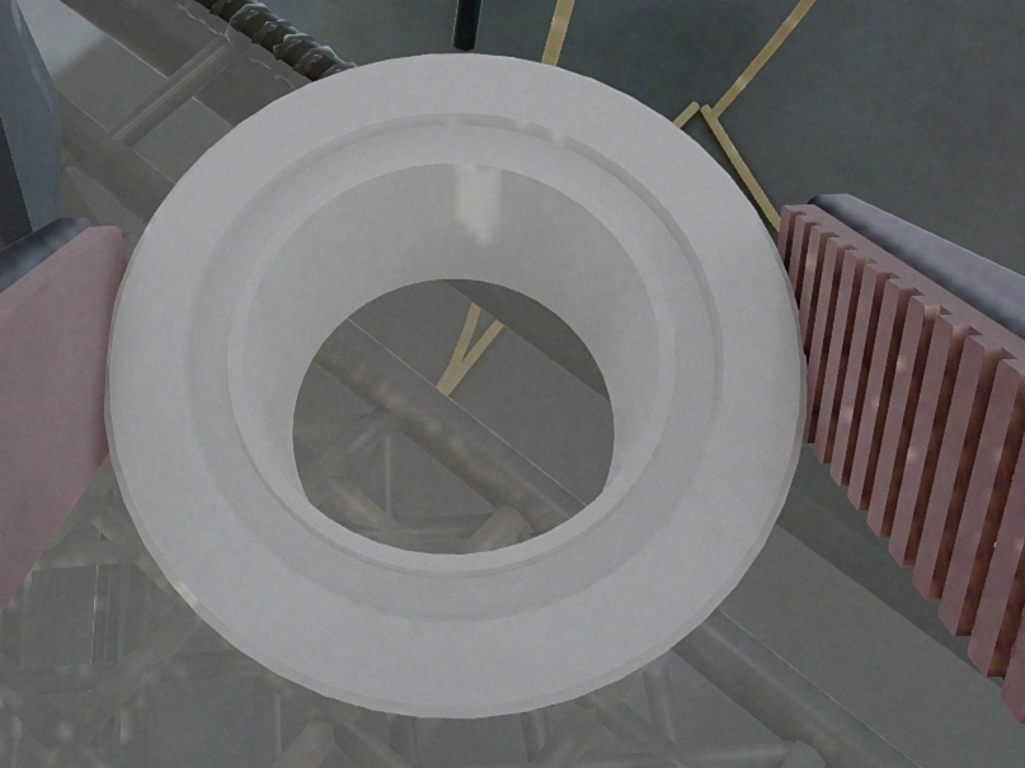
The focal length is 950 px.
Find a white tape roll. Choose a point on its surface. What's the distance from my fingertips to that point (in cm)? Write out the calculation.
Where the fingertips would meet: pixel (447, 282), depth ≈ 10.7 cm
White tape roll: pixel (206, 310), depth ≈ 9.5 cm
Forward = object depth - fingertip depth = 9.5 - 10.7 = -1.2 cm
Right of the fingertips ≈ -2.5 cm
Down from the fingertips ≈ 0.4 cm
Straight-line distance = sqrt(forward^2 + right^2 + down^2) = sqrt((-1.2)^2 + (-2.5)^2 + 0.4^2) = 2.8 cm
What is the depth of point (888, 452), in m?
0.073
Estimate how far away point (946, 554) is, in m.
0.066
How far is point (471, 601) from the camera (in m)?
0.085
